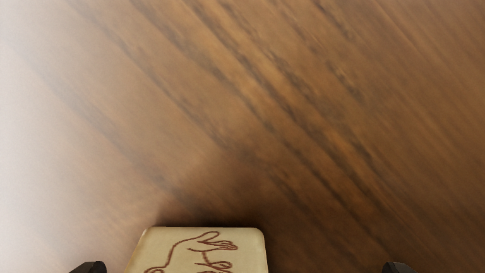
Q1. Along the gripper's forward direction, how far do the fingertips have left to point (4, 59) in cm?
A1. 2.5

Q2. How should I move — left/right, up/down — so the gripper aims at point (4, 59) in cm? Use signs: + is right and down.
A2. (-5.4, -4.3)

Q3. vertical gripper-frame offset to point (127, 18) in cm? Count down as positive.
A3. -5.2

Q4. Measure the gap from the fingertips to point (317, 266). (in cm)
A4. 2.5

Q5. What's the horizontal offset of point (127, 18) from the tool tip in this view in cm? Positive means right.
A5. -2.6

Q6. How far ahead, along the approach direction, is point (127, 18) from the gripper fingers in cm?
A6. 2.7

